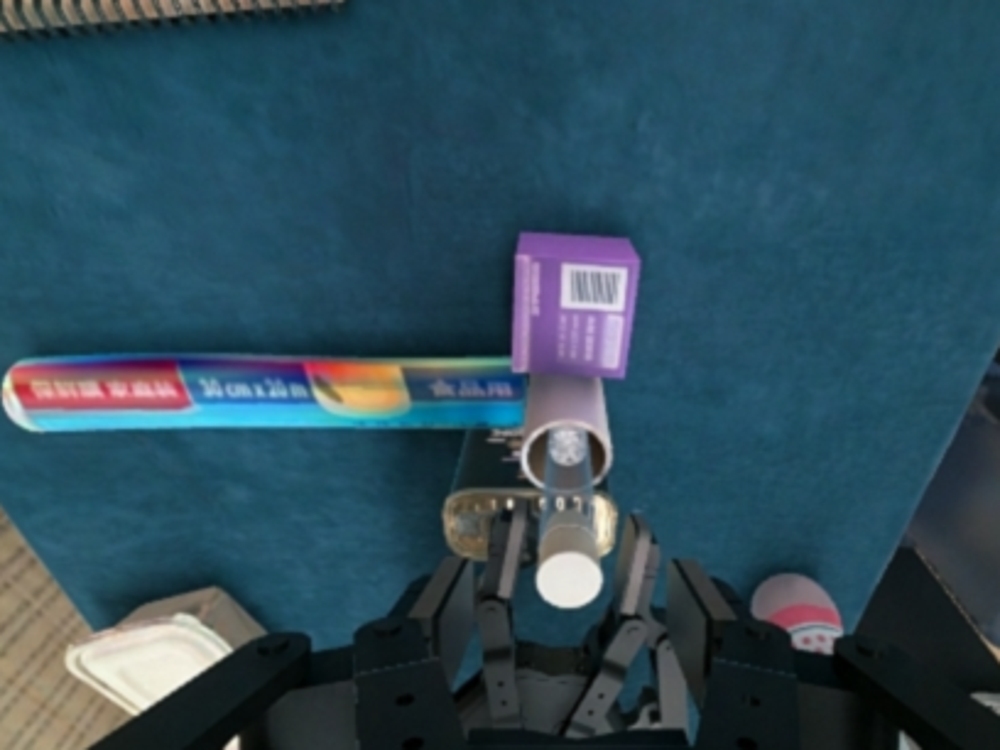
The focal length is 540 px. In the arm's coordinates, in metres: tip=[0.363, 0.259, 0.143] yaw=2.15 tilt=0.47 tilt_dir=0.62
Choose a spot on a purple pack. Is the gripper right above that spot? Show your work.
Purple pack: at (579, 273)
Going straight down, the gripper lands at: (562, 329)
Offset right in the picture ≈ 0.008 m
Offset up in the picture ≈ 0.031 m
Picture right, in the arm's axes = (cos(yaw), sin(yaw)) = (cos(2.15), sin(2.15)) = (-0.547, 0.837)
Picture up, in the arm's axes = (-sin(yaw), cos(yaw)) = (-0.837, -0.547)
Move = offset right × picture right + offset up × picture up = 0.008 × (-0.547, 0.837) + 0.031 × (-0.837, -0.547) = (-0.030, -0.010) m
Target = tip + move = (0.363, 0.259) + (-0.030, -0.010) = (0.333, 0.249) m
Distance to move = √((-0.030)² + (-0.010)²) = 0.032 m
Lined up (within 0.02 m)? 0.032 ≥ 0.02, so no
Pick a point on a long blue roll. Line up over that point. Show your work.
Long blue roll: at (236, 381)
Going straight down, the gripper lands at: (562, 329)
Offset right in the picture ≈ -0.188 m
Offset up in the picture ≈ -0.039 m
Picture right, in the arm's axes = (cos(yaw), sin(yaw)) = (cos(2.15), sin(2.15)) = (-0.547, 0.837)
Picture up, in the arm's axes = (-sin(yaw), cos(yaw)) = (-0.837, -0.547)
Move = offset right × picture right + offset up × picture up = -0.188 × (-0.547, 0.837) + (-0.039) × (-0.837, -0.547) = (0.135, -0.136) m
Target = tip + move = (0.363, 0.259) + (0.135, -0.136) = (0.498, 0.123) m
Distance to move = √(0.135² + (-0.136)²) = 0.192 m
Lined up before moving (within 0.02 m)? 0.192 ≥ 0.02, so no
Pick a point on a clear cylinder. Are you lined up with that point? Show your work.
Clear cylinder: at (560, 511)
Going straight down, the gripper lands at: (562, 329)
Offset right in the picture ≈ -0.003 m
Offset up in the picture ≈ -0.010 m
Picture right, in the arm's axes = (cos(yaw), sin(yaw)) = (cos(2.15), sin(2.15)) = (-0.547, 0.837)
Picture up, in the arm's axes = (-sin(yaw), cos(yaw)) = (-0.837, -0.547)
Move = offset right × picture right + offset up × picture up = -0.003 × (-0.547, 0.837) + (-0.010) × (-0.837, -0.547) = (0.010, 0.003) m
Target = tip + move = (0.363, 0.259) + (0.010, 0.003) = (0.373, 0.262) m
Distance to move = √(0.010² + 0.003²) = 0.010 m
Lined up (within 0.02 m)? 0.010 < 0.02, so yes
